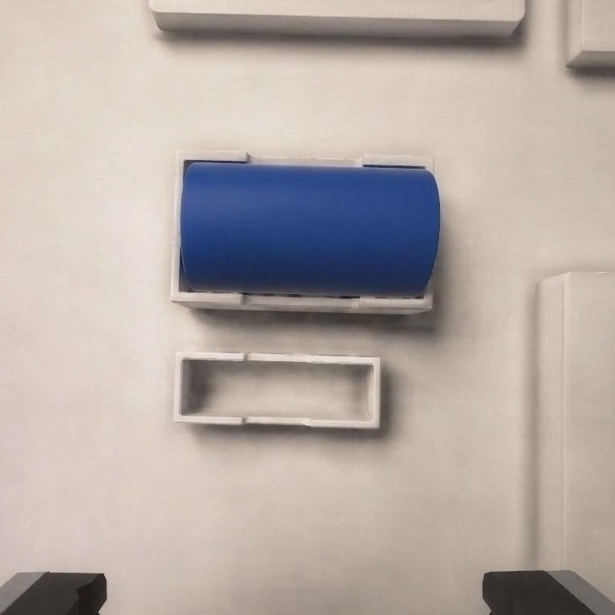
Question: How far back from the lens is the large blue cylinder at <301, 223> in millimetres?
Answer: Around 98 millimetres.

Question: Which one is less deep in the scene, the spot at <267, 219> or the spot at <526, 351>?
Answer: The spot at <267, 219> is nearer.

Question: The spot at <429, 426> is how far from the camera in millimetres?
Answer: I'd say 129 millimetres.

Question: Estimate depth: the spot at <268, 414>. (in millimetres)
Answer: It's 120 millimetres away.

